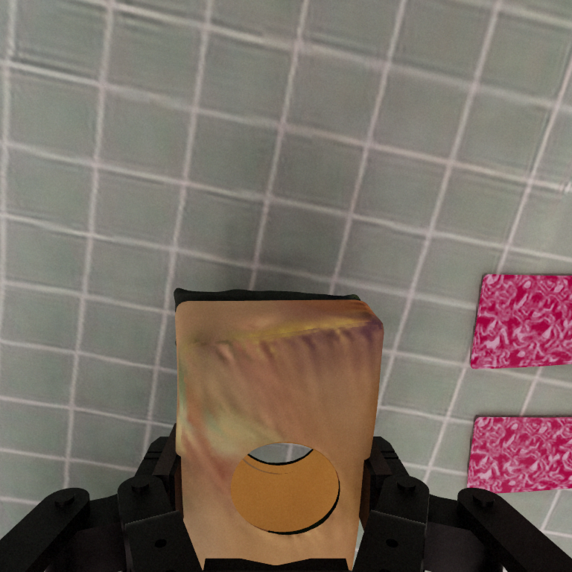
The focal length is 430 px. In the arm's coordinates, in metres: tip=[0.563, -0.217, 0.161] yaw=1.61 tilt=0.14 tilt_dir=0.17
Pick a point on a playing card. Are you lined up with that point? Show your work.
Playing card: pixel (517, 327)
Spot straight below the gripper: (264, 336)
Error right in the image ≈ 0.153 m
Error up in the image ≈ 0.006 m
Image right, in the arm's axes = (cos(yaw), sin(yaw)) = (cos(1.61), sin(1.61)) = (-0.039, 0.999)
Image up, in the arm's axes = (-sin(yaw), cos(yaw)) = (-0.999, -0.039)
Move = error right × image right + error up × image up = 0.153 × (-0.039, 0.999) + 0.006 × (-0.999, -0.039) = (-0.012, 0.153) m
Target = tip + move = (0.563, -0.217) + (-0.012, 0.153) = (0.551, -0.064) m
Length of the move = √((-0.012)² + 0.153²) = 0.153 m
Lined up (within 0.02 m)? 0.153 ≥ 0.02, so no
